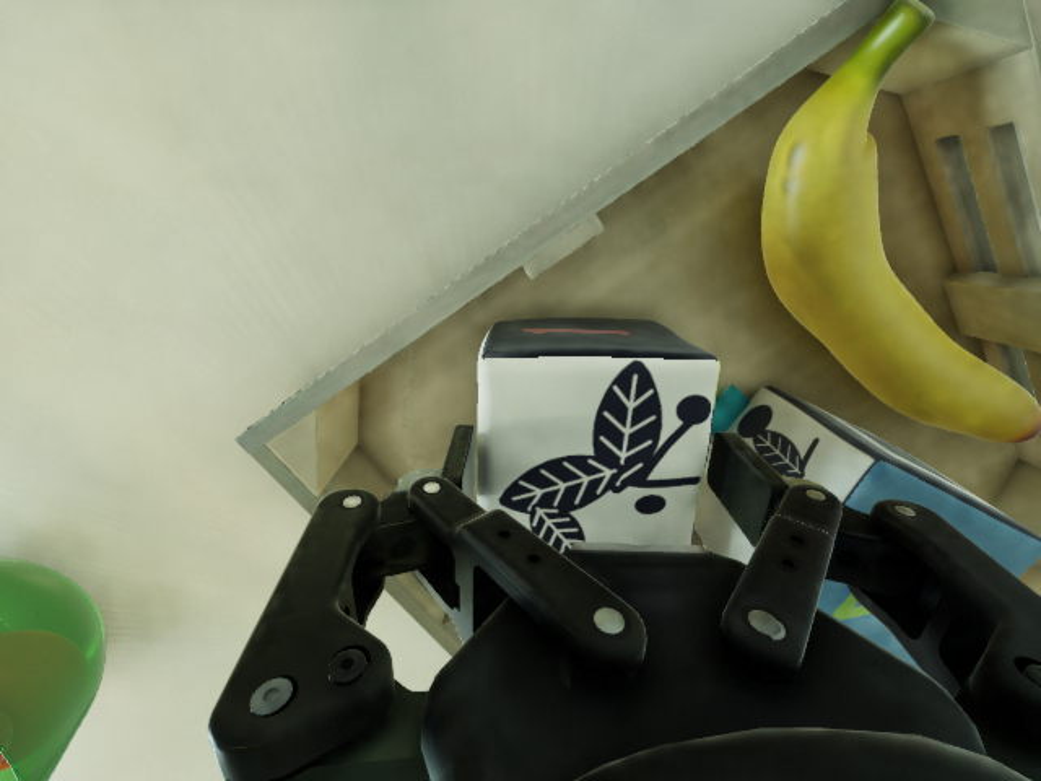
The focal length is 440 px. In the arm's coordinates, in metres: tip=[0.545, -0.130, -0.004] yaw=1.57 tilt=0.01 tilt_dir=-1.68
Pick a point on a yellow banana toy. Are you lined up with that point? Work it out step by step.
Yellow banana toy: pixel (805, 215)
Spot straight below the gripper: (575, 394)
Error right in the image ~ 0.071 m
Error up in the image ~ 0.084 m
Image right, in the arm's axes = (cos(yaw), sin(yaw)) = (cos(1.57), sin(1.57)) = (0.001, 1.000)
Image up, in the arm's axes = (-sin(yaw), cos(yaw)) = (-1.000, 0.001)
Move = error right * image right + error up * image up = 0.071 * (0.001, 1.000) + 0.084 * (-1.000, 0.001) = (-0.084, 0.071) m
Target = tip + move = (0.545, -0.130) + (-0.084, 0.071) = (0.461, -0.059) m
Distance to move = sqrt((-0.084)**2 + 0.071**2) = 0.110 m
Lined up (within 0.02 m)? 0.110 >= 0.02, so no
